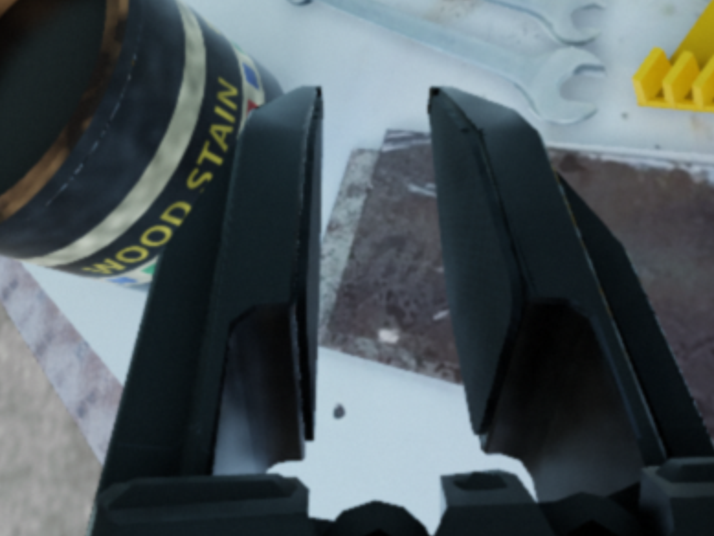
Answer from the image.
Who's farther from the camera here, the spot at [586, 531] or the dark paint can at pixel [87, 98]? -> the dark paint can at pixel [87, 98]
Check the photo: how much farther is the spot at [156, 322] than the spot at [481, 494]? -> 34 mm
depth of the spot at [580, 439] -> 62 mm
